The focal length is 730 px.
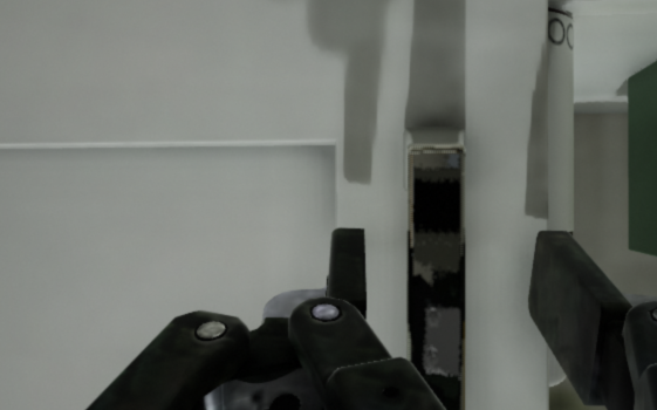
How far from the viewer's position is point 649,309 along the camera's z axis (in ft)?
0.41

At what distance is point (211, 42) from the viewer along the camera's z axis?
0.20 meters

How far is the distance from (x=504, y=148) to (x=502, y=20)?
3.3cm

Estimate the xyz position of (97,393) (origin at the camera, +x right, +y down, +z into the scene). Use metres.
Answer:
(-0.067, 0.055, 0.213)

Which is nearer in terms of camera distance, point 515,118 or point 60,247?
point 515,118

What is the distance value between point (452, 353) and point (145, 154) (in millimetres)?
106

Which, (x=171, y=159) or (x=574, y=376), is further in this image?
(x=171, y=159)

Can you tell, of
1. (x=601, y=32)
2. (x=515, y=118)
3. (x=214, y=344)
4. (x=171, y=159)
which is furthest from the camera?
(x=601, y=32)

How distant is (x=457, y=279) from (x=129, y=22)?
11.5 cm

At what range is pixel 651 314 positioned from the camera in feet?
0.40

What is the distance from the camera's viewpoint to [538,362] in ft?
0.62

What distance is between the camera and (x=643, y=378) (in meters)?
0.10

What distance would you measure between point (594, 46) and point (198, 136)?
15.7 cm

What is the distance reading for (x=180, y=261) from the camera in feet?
0.69

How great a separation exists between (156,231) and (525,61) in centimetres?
11.2

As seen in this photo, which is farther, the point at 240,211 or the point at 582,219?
the point at 582,219

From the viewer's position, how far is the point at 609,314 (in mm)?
132

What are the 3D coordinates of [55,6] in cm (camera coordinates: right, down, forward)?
(-7.7, -5.6, 20.5)

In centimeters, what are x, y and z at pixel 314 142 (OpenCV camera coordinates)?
(-0.4, -1.7, 19.7)

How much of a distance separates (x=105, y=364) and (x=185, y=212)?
0.165 feet

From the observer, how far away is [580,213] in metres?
0.48

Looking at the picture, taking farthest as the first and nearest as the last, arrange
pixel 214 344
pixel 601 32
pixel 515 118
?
pixel 601 32
pixel 515 118
pixel 214 344

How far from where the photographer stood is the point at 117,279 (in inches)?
8.35
